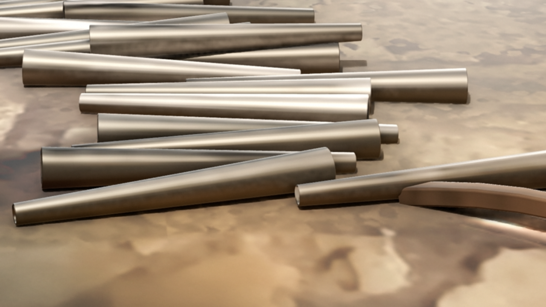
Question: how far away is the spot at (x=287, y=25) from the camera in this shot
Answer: 95.3 cm.

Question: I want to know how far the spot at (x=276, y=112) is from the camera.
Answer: 88.1 cm.

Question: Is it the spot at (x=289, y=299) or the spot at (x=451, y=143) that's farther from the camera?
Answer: The spot at (x=451, y=143).

